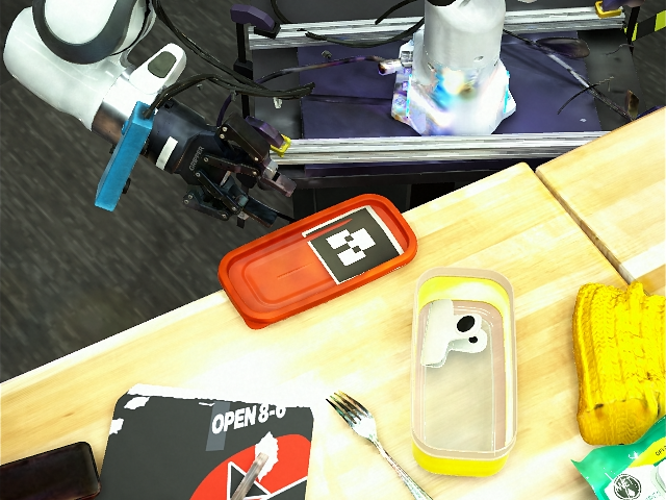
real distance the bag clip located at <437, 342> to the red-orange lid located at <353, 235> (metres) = 0.20
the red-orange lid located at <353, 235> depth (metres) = 1.52
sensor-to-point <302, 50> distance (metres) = 1.97
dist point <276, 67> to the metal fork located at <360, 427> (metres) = 0.80
